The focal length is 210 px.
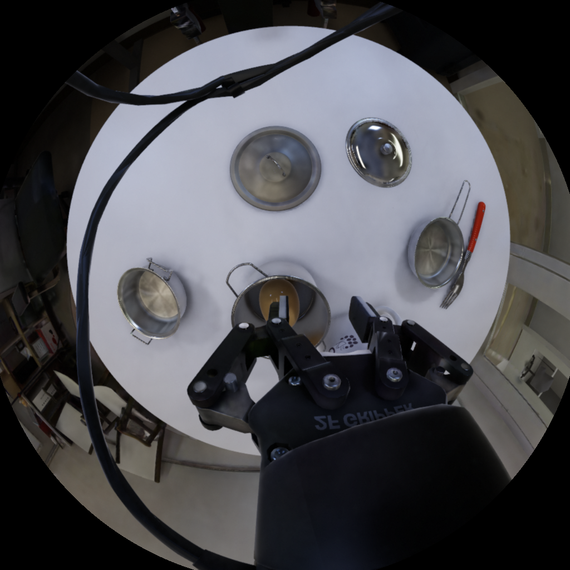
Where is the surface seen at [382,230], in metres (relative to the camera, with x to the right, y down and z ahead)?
(0.121, -0.068, 0.230)

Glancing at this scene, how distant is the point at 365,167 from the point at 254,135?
0.129 metres

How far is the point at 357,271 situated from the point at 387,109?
8.74 inches

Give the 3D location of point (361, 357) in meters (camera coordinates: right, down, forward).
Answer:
(0.037, 0.035, 0.090)

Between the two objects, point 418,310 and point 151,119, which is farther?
point 418,310

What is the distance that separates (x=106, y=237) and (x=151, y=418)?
1306 mm

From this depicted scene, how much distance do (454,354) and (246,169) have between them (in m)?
0.243

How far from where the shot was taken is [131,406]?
31.44 inches

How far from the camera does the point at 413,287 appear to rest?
0.261 m

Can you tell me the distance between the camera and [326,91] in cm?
16.4

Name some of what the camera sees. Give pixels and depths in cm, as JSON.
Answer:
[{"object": "silver pan", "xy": [434, 238], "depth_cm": 23.3}, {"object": "silver lid", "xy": [364, 150], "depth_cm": 18.7}, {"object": "chair", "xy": [73, 382], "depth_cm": 85.3}, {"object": "open silver pot", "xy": [137, 293], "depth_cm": 24.7}, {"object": "red handled fork", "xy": [458, 288], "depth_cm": 25.1}]

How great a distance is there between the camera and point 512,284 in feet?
2.215

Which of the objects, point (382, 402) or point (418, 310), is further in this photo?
point (418, 310)

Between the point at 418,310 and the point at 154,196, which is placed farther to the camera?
the point at 418,310

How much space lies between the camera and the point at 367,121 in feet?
0.578

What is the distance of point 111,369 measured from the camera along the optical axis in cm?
31.1

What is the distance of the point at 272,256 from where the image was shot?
0.783 feet

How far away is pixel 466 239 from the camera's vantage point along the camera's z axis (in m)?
0.234
